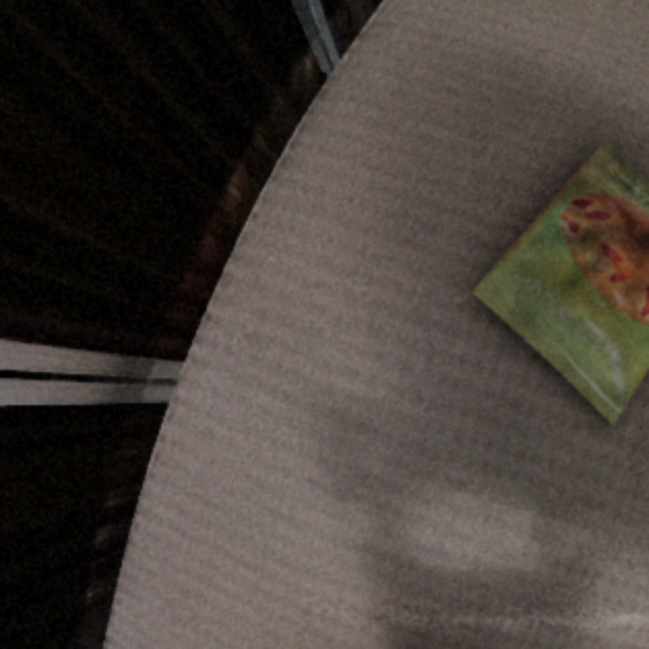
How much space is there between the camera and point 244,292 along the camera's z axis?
10.24 inches

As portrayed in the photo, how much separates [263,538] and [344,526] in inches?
1.72

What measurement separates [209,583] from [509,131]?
0.941 feet

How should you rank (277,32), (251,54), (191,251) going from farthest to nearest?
(277,32) → (251,54) → (191,251)

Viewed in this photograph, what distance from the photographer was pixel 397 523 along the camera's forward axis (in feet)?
0.741

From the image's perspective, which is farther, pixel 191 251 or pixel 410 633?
pixel 191 251

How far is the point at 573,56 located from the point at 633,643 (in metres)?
0.323

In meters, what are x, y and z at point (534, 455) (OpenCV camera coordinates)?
(0.095, 0.061, 0.213)

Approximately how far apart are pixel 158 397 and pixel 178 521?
1.207ft

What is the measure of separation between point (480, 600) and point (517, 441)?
0.269ft

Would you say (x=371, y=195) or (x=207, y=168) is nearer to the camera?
(x=371, y=195)

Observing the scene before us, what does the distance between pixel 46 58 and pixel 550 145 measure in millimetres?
397

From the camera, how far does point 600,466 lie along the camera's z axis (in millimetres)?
204

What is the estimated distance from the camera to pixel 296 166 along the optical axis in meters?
0.262

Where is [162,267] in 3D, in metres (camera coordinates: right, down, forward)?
(-0.194, -0.066, 0.580)

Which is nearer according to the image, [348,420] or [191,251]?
[348,420]

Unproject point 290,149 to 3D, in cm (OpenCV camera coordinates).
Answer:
(-2.1, -9.3, 26.5)

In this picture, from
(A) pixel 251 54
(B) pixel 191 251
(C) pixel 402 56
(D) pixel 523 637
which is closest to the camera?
(D) pixel 523 637

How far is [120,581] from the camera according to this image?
26.3 cm

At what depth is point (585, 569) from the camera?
7.82 inches

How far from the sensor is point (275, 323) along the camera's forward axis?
0.831 ft

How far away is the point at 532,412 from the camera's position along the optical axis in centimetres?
21.6

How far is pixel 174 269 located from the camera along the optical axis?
1.995 ft
